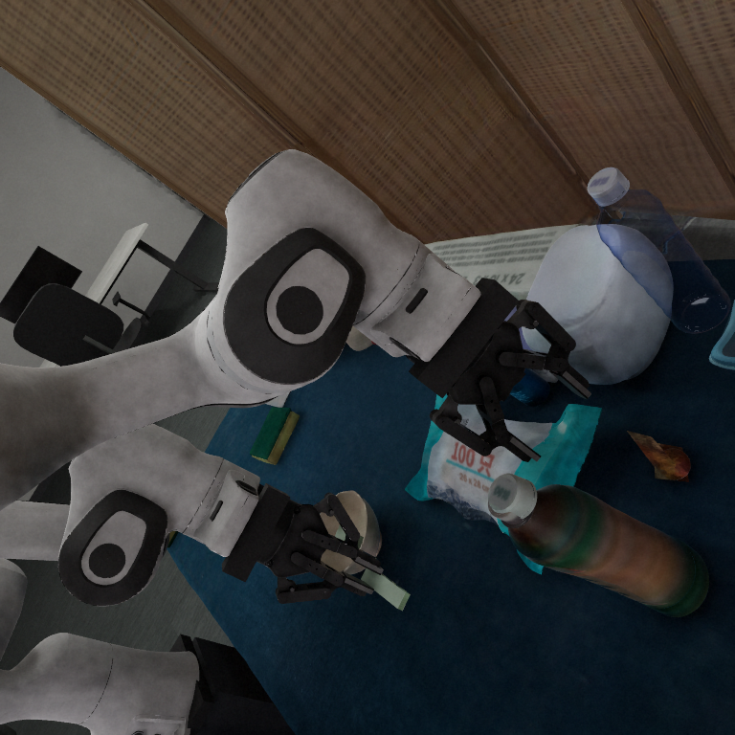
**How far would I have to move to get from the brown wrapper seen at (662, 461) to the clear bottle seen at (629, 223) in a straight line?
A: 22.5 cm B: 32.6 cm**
A

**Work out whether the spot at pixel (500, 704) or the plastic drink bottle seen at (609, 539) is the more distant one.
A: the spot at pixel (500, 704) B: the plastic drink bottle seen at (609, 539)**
A

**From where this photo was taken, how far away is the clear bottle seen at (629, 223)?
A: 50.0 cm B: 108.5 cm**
A

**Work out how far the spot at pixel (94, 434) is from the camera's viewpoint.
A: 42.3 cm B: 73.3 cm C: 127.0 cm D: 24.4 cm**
A

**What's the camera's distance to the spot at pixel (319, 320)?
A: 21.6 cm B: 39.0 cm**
B

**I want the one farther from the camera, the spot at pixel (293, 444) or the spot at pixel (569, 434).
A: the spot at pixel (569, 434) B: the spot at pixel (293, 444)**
B

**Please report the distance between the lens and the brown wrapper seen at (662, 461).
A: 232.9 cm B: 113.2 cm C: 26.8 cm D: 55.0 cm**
D

